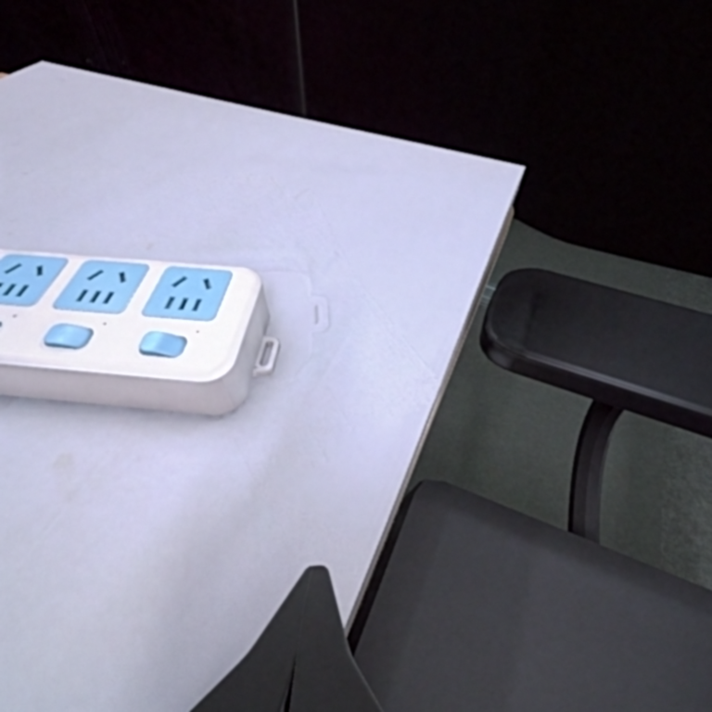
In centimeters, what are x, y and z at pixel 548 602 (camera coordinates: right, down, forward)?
(14.4, 18.4, 33.5)

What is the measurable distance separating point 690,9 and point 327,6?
0.71m

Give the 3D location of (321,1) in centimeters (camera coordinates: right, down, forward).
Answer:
(-7.1, -72.0, 91.1)

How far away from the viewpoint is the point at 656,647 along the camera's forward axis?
31.8 cm

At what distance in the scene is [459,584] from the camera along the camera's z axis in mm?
342

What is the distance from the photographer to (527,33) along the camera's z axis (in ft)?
3.48

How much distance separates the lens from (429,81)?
109.0 cm

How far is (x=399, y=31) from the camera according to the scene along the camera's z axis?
1003mm

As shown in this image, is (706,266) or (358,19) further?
(706,266)

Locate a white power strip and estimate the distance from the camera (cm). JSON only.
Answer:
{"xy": [173, 342], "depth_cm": 18.9}

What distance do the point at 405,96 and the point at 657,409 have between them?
1064 millimetres

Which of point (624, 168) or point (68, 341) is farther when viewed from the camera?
point (624, 168)

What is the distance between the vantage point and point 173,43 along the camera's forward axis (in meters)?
1.26

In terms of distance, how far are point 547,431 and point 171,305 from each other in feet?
2.89

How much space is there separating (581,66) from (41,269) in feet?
3.99

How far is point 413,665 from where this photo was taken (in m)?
0.31

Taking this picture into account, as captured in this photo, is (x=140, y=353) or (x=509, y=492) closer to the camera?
(x=140, y=353)

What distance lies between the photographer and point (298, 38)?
3.265 feet
